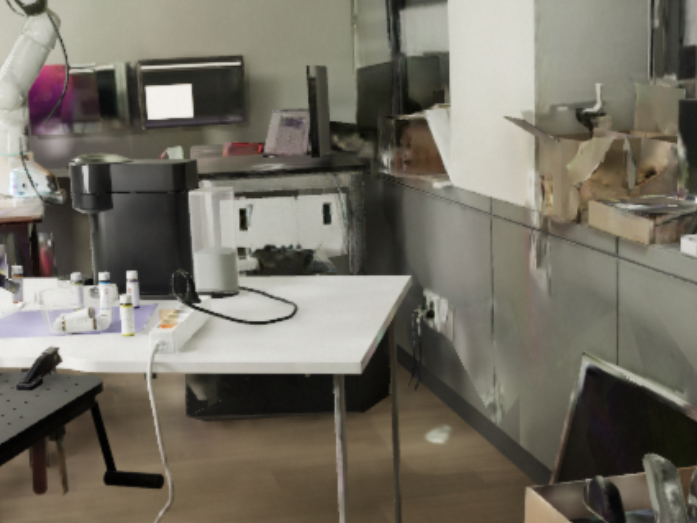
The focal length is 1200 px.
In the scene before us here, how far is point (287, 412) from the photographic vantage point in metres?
4.132

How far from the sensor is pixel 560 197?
3.159 meters

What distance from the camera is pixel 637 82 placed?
328.3 cm

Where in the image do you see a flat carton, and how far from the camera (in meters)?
(651, 228), 2.677 meters

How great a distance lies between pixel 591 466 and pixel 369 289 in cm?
73.3

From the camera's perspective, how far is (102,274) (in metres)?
2.475

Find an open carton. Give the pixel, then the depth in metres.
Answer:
(574, 164), 3.021 metres

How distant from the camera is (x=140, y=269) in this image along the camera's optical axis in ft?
8.529

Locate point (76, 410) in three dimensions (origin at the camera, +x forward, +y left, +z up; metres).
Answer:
(1.742, 0.397, -0.218)

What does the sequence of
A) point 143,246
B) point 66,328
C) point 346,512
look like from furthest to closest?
point 143,246, point 66,328, point 346,512

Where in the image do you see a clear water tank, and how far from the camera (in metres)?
(225,274), 2.577 metres

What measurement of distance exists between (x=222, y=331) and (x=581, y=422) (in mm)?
1110

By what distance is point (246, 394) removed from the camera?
4.089m

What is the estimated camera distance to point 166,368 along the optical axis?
205.4 centimetres

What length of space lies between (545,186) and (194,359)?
148.7 cm

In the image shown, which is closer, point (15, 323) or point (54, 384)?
point (54, 384)

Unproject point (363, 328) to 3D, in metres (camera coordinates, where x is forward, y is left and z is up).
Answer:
(2.241, -0.028, -0.126)

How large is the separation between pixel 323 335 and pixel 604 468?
0.958 metres

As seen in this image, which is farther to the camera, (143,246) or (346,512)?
(143,246)

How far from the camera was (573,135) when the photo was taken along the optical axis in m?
3.288
